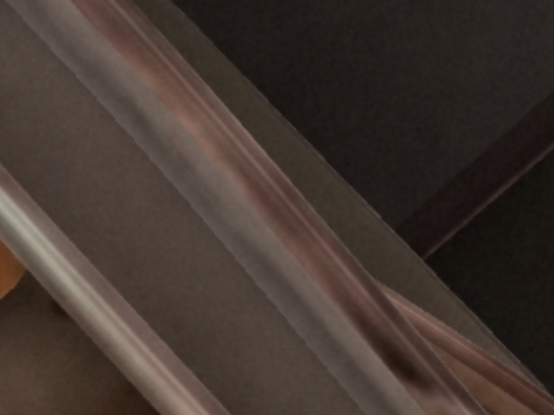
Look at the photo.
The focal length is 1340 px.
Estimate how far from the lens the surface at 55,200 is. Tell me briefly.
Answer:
About 11.2 in from the camera.
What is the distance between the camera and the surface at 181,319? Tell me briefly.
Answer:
Roughly 11.1 in.
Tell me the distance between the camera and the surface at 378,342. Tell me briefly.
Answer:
About 8.9 in from the camera.
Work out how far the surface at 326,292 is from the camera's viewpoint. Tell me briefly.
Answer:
Around 9.0 in.
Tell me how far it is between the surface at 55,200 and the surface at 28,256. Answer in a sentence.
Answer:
That's roughly 3.9 in.
